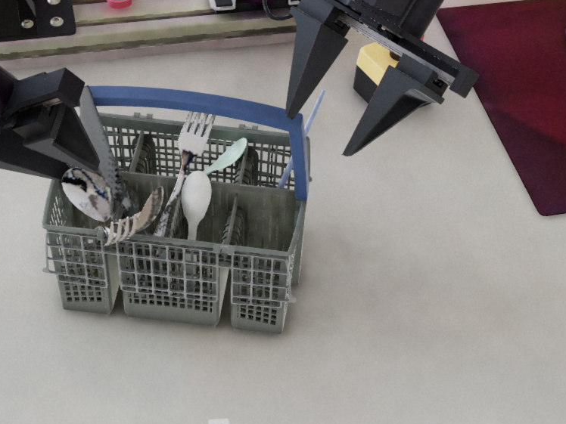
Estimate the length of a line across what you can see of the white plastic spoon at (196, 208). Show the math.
True span ~ 5.7 cm
Edges: (196, 170), (196, 232)
Span in the image = 232 - 170 = 62 px
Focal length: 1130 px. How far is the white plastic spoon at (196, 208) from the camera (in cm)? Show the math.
Depth = focal length * true span / span in the image = 1130 * 5.7 / 62 = 103.9 cm
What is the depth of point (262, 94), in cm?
127.3
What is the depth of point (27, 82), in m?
0.817
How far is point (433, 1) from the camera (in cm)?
83.6
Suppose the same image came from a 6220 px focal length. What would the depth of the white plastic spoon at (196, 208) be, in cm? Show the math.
Depth = focal length * true span / span in the image = 6220 * 5.7 / 62 = 571.8 cm
